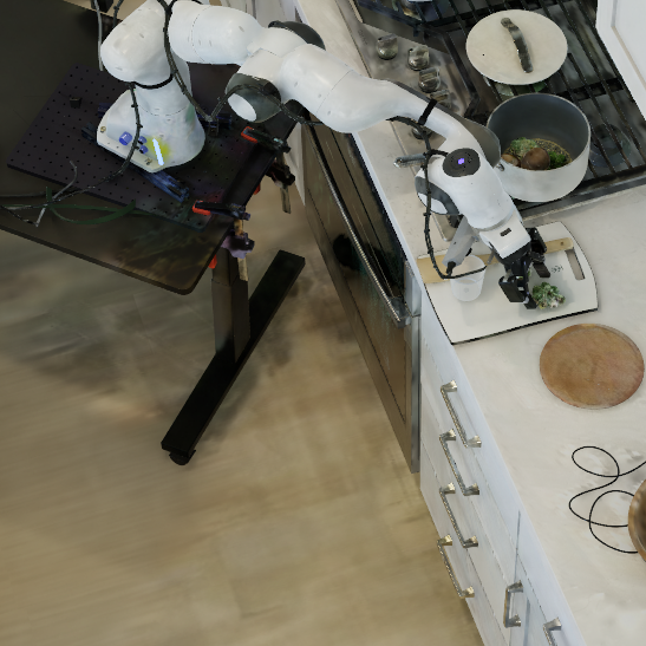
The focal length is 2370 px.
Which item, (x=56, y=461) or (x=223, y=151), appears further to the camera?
(x=56, y=461)

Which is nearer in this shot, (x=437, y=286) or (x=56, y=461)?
(x=437, y=286)

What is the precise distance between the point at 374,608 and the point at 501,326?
0.982 meters

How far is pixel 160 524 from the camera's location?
526.2 cm

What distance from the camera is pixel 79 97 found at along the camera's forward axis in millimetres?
5003

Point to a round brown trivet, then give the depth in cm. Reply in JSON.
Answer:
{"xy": [561, 373], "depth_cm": 432.4}

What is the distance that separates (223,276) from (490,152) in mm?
1013

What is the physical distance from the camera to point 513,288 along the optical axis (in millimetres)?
4311

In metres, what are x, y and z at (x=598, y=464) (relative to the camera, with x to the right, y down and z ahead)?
(0.489, 0.252, 4.212)

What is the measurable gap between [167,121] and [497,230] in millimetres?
845

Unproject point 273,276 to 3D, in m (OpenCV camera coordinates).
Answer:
(-0.116, -0.108, 5.556)

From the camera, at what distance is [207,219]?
480.7 cm

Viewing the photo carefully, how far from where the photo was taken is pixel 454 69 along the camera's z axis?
187.77 inches

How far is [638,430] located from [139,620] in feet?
4.500

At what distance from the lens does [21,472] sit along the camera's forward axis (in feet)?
17.563

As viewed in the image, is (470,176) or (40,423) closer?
(470,176)

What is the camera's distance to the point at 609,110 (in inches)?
185.84

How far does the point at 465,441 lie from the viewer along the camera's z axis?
14.544 feet
